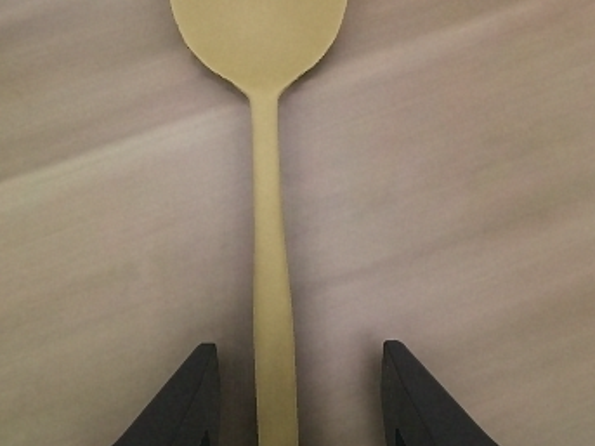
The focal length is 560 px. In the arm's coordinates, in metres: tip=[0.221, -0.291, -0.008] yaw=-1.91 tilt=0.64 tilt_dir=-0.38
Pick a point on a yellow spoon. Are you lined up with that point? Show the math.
Yellow spoon: at (252, 19)
Where the gripper would land if lowered straight down: (296, 352)
Offset right in the picture ≈ -0.010 m
Offset up in the picture ≈ 0.078 m
Picture right, in the arm's axes = (cos(yaw), sin(yaw)) = (cos(-1.91), sin(-1.91)) = (-0.333, -0.943)
Picture up, in the arm's axes = (-sin(yaw), cos(yaw)) = (0.943, -0.333)
Move = offset right × picture right + offset up × picture up = -0.010 × (-0.333, -0.943) + 0.078 × (0.943, -0.333) = (0.077, -0.017) m
Target = tip + move = (0.221, -0.291) + (0.077, -0.017) = (0.298, -0.308) m
Length of the move = √(0.077² + (-0.017)²) = 0.079 m
Lined up (within 0.02 m)? 0.079 ≥ 0.02, so no
